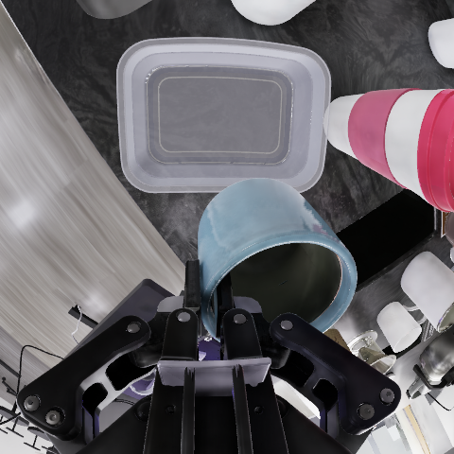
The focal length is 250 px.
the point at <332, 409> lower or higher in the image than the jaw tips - lower
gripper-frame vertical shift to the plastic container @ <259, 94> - up by 10.3 cm
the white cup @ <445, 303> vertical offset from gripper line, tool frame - down by 13.5 cm
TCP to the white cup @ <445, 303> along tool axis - 5.6 cm
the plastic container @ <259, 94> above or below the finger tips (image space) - above
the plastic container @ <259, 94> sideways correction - right by 5.8 cm
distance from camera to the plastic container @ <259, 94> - 23.7 cm
